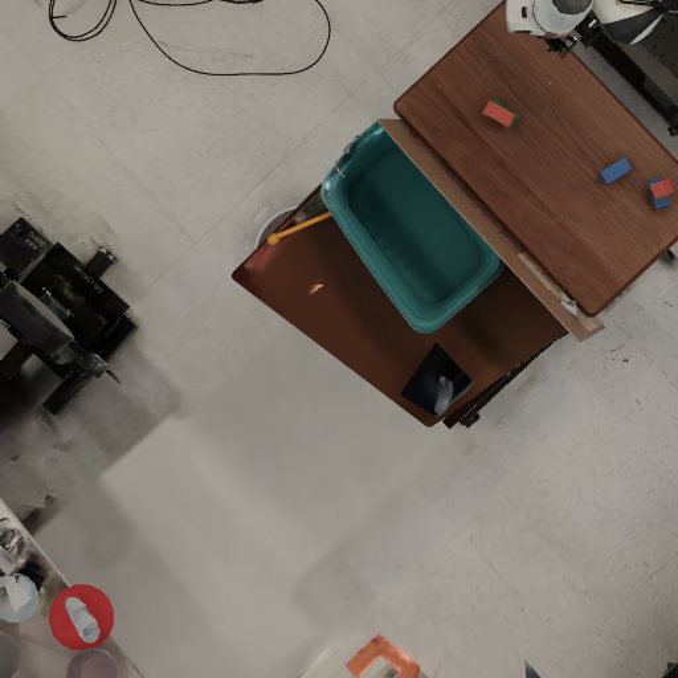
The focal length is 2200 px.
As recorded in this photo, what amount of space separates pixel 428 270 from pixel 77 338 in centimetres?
101.6

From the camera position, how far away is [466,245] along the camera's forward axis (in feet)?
15.160

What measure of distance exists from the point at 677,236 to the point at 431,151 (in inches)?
21.18

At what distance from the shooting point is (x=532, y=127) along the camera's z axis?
14.743ft

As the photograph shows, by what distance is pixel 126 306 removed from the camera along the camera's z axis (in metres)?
5.221

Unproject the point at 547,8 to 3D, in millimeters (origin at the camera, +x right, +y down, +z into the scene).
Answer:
(368, -583, 3879)

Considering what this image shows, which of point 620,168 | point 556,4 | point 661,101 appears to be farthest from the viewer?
point 661,101

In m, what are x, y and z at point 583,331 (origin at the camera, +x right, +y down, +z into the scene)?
(0.488, -0.015, 4.391)

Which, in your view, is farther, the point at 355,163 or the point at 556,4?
the point at 355,163

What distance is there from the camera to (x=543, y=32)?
13.066 ft

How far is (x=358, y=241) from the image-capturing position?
4.504 meters

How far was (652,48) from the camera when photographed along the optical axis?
4514 millimetres

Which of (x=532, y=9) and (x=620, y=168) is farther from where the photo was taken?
(x=620, y=168)

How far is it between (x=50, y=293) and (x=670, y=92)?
4.970ft

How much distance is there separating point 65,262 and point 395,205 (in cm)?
97.8

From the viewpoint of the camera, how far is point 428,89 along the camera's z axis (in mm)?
4519

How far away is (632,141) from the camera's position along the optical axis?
4.473 meters
